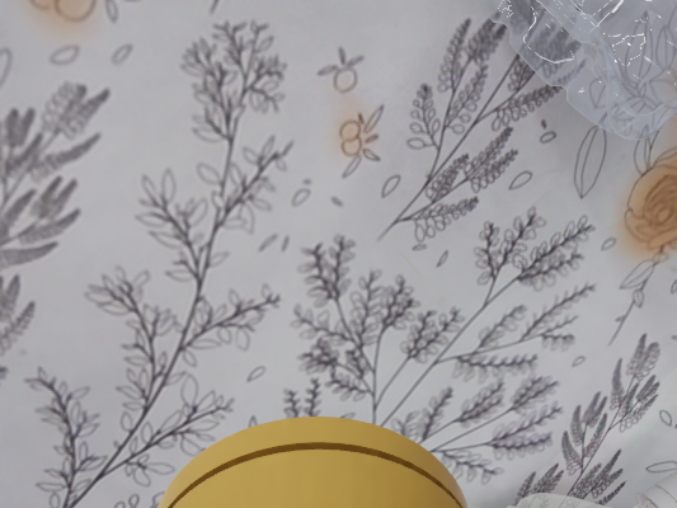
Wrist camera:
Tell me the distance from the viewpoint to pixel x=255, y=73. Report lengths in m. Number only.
0.227
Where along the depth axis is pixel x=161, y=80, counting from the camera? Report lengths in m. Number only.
0.221
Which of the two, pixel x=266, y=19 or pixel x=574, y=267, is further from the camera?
pixel x=574, y=267
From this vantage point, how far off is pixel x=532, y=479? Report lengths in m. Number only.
0.305
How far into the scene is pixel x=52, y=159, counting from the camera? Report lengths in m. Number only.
0.221
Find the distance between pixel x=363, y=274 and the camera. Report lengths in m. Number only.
0.257
